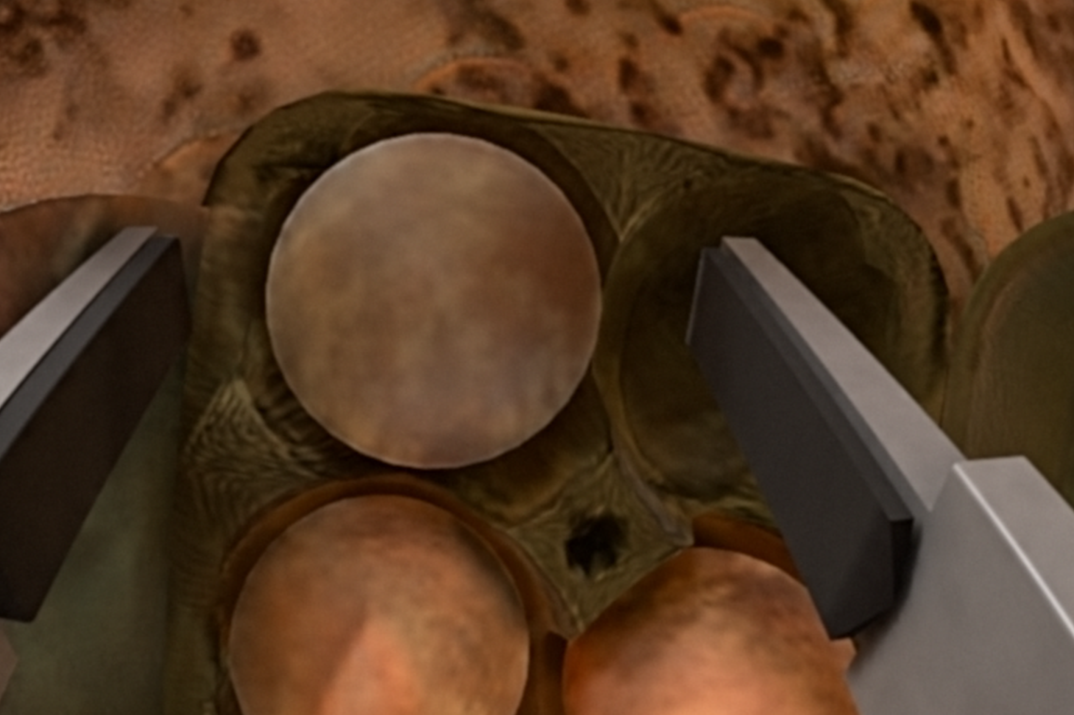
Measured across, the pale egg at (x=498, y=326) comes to 37 millimetres.
